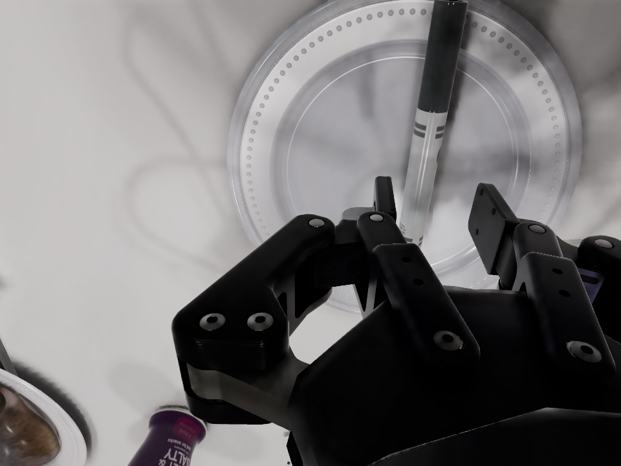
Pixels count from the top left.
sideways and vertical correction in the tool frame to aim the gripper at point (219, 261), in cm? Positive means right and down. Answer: [-12, 7]
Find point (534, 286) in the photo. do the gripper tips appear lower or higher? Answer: Higher.
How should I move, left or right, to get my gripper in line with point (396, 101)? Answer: left
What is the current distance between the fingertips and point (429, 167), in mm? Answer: 37
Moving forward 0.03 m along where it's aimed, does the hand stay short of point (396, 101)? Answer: Yes.
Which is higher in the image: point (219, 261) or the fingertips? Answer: The fingertips.
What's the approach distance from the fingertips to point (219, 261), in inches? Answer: 2
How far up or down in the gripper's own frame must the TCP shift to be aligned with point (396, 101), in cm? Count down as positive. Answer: -3
